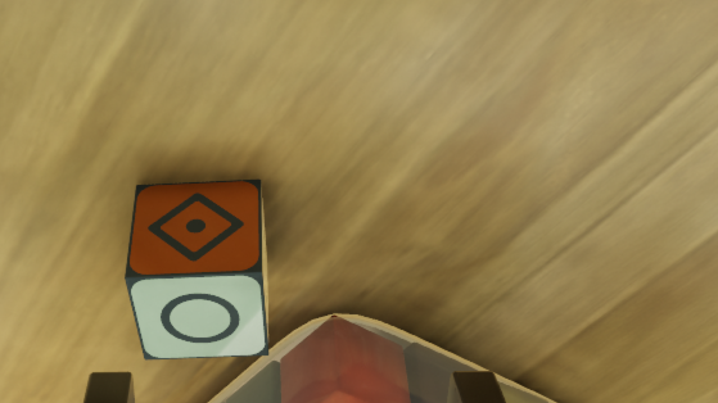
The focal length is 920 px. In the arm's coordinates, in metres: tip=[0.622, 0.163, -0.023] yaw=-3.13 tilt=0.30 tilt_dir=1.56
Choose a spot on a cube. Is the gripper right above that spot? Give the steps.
Cube: pixel (179, 275)
Going straight down, the gripper lands at: (281, 156)
Gap right in the image ≈ -0.021 m
Gap up in the image ≈ -0.008 m
Image right, in the arm's axes = (cos(yaw), sin(yaw)) = (cos(-3.13), sin(-3.13)) = (-1.000, -0.012)
Image up, in the arm's axes = (-sin(yaw), cos(yaw)) = (0.012, -1.000)
Move = gap right × image right + gap up × image up = -0.021 × (-1.000, -0.012) + (-0.008) × (0.012, -1.000) = (0.021, 0.008) m
Target = tip + move = (0.622, 0.163) + (0.021, 0.008) = (0.643, 0.171) m
Length of the move = √(0.021² + 0.008²) = 0.022 m
Lined up (within 0.02 m)? 0.022 ≥ 0.02, so no
